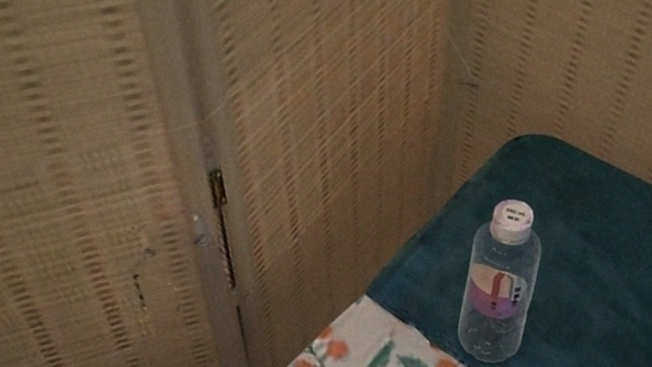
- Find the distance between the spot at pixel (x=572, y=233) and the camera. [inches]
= 32.7
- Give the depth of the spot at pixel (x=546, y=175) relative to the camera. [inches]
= 35.0
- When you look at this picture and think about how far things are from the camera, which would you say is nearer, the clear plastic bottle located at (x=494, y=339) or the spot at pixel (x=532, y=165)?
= clear plastic bottle located at (x=494, y=339)
